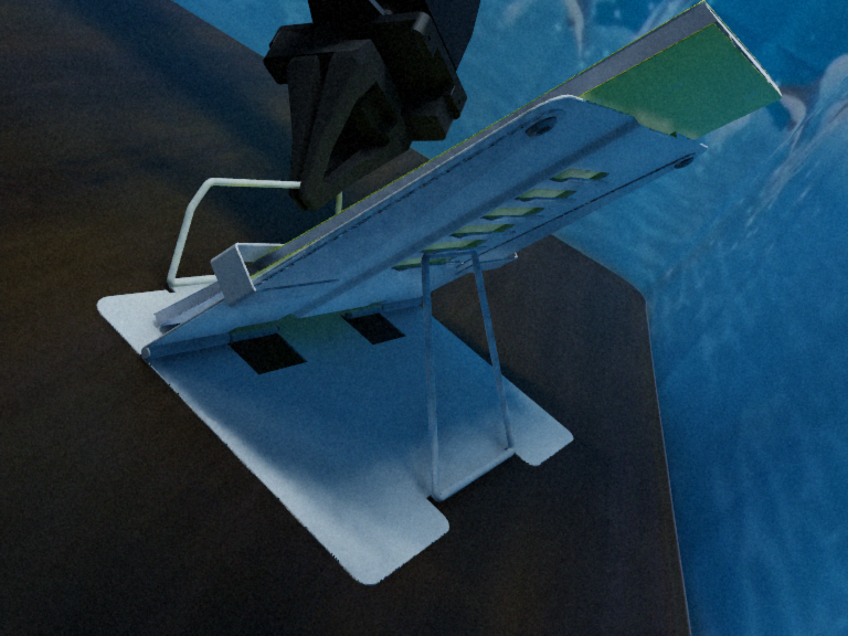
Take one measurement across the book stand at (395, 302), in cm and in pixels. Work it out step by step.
Physical size: about 17.9 cm
Edges: (236, 456), (602, 105)
Size in pixels = sqrt((602 - 236)^2 + (456 - 105)^2) = 507 px
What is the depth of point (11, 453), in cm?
23.9
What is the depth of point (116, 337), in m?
0.311
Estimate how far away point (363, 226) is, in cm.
25.7
